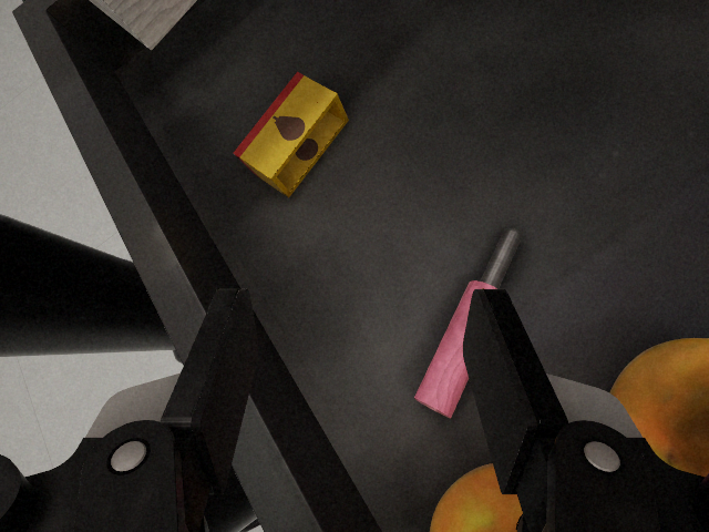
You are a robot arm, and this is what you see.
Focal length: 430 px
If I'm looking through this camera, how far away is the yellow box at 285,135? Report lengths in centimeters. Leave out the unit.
29.5
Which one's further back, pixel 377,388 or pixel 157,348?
pixel 157,348
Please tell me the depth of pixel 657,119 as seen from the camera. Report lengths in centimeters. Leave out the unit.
27.0
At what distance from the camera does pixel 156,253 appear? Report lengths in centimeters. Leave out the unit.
25.0
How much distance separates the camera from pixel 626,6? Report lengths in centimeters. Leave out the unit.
29.4
